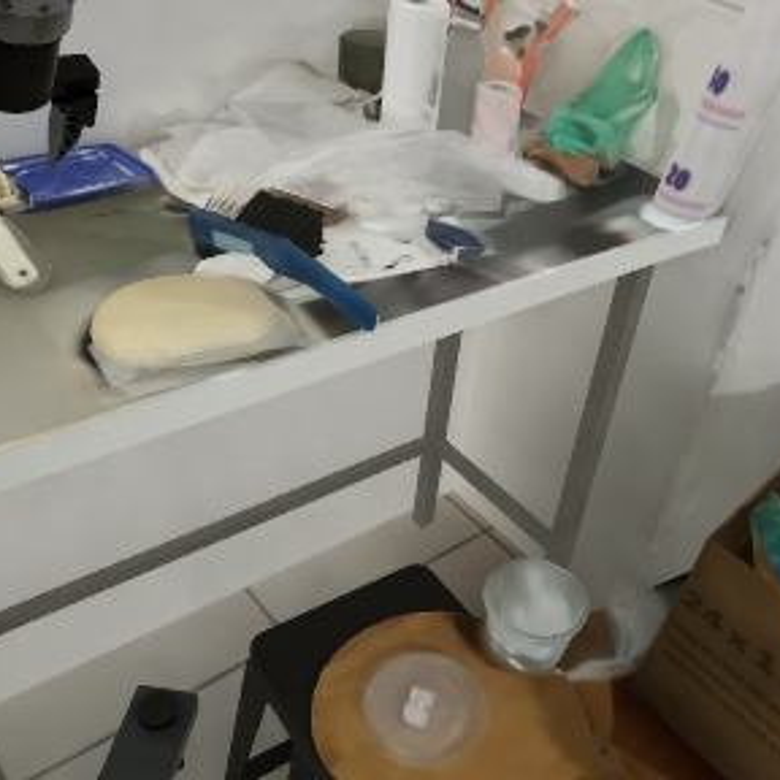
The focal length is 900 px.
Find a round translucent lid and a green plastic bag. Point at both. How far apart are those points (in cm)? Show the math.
Round translucent lid: at (415, 716), depth ≈ 96.6 cm
Green plastic bag: at (616, 131), depth ≈ 114.0 cm
Offset across the image ≈ 72.7 cm
Depth offset = 114.0 − 96.6 = 17.4 cm
Total distance = √(offset across the image² + depth offset²) = √(72.7² + 17.4²) = 74.8 cm
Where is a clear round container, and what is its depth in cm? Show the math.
Location: (553, 605)
Edge pixels: (534, 557), (534, 670)
Apparent size = 670 − 557 = 113 px
Actual size ≈ 13.0 cm
Distance from the camera = focal length × actual size ÷ apparent size = 900 × 13.0 ÷ 113 = 103.5 cm
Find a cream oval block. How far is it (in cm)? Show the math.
Location: (218, 318)
Edge pixels: (92, 338), (281, 296)
Apparent size = √((281 − 92)² + (338 − 296)²) = 194 px
Actual size ≈ 15.8 cm
Distance from the camera = focal length × actual size ÷ apparent size = 900 × 15.8 ÷ 194 = 73.3 cm
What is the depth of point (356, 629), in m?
1.066
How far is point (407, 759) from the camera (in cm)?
92.8
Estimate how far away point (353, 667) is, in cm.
101.2
